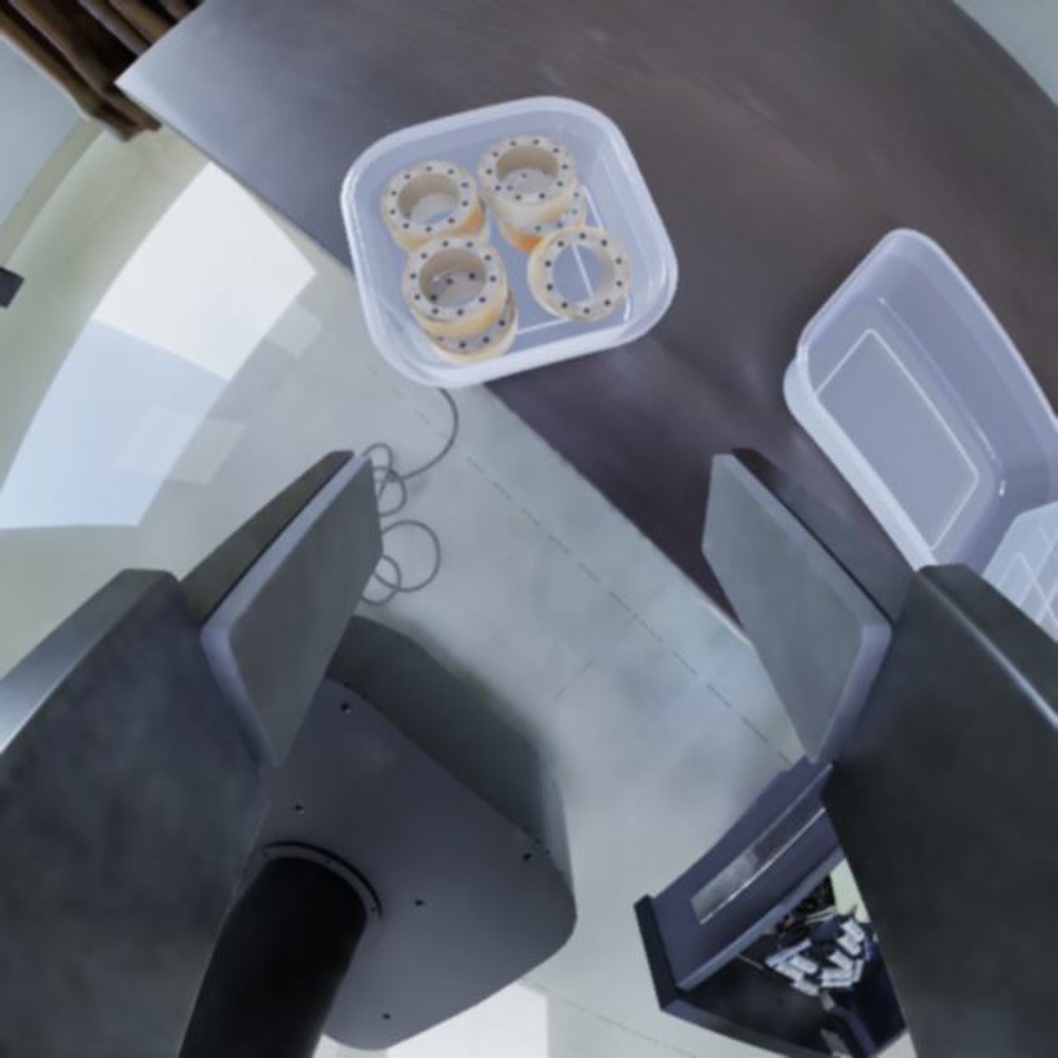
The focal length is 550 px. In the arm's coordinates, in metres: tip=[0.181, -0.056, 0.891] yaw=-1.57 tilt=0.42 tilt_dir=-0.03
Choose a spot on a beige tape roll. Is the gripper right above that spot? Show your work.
Beige tape roll: at (397, 197)
Spot straight below the gripper: (531, 511)
Offset right in the image ~ -0.057 m
Offset up in the image ~ 0.132 m
Image right, in the arm's axes = (cos(yaw), sin(yaw)) = (cos(-1.57), sin(-1.57)) = (0.001, -1.000)
Image up, in the arm's axes = (-sin(yaw), cos(yaw)) = (1.000, 0.001)
Move = offset right * image right + offset up * image up = -0.057 * (0.001, -1.000) + 0.132 * (1.000, 0.001) = (0.132, 0.057) m
New position = tip + move = (0.181, -0.056) + (0.132, 0.057) = (0.313, 0.001) m
Length of the move = sqrt(0.132**2 + 0.057**2) = 0.144 m
Lined up (within 0.02 m)? 0.144 >= 0.02, so no
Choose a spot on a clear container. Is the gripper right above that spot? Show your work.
Clear container: at (971, 486)
Spot straight below the gripper: (531, 511)
Offset right in the image ~ 0.243 m
Offset up in the image ~ 0.012 m
Image right, in the arm's axes = (cos(yaw), sin(yaw)) = (cos(-1.57), sin(-1.57)) = (0.001, -1.000)
Image up, in the arm's axes = (-sin(yaw), cos(yaw)) = (1.000, 0.001)
Move = offset right * image right + offset up * image up = 0.243 * (0.001, -1.000) + 0.012 * (1.000, 0.001) = (0.012, -0.243) m
New position = tip + move = (0.181, -0.056) + (0.012, -0.243) = (0.193, -0.299) m
Length of the move = sqrt(0.012**2 + (-0.243)**2) = 0.243 m
Lined up (within 0.02 m)? 0.243 >= 0.02, so no
